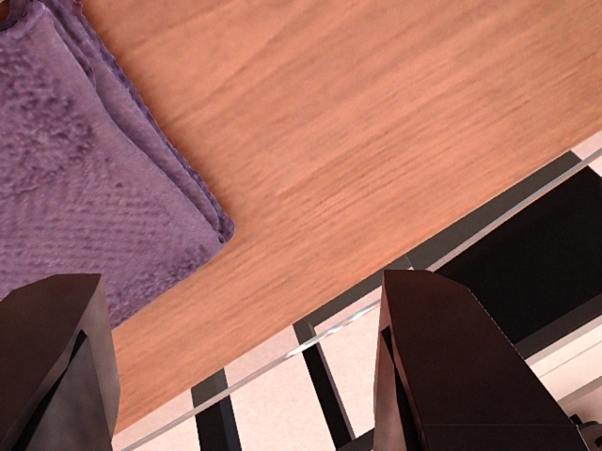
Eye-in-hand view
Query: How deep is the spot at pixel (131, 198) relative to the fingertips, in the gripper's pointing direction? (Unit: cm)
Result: Approx. 10.0 centimetres
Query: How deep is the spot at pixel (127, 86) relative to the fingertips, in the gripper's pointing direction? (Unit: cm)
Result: Approx. 10.8 centimetres
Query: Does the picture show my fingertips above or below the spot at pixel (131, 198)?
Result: Below
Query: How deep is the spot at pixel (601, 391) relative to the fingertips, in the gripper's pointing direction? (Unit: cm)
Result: Approx. 18.2 centimetres
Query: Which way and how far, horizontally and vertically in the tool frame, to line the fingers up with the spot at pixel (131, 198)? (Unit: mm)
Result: 42 millimetres to the left, 34 millimetres down
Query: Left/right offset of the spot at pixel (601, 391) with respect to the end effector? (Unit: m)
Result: 0.164 metres to the right
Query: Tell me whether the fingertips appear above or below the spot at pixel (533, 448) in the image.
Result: Above
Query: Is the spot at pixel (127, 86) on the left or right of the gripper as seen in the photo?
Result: Left
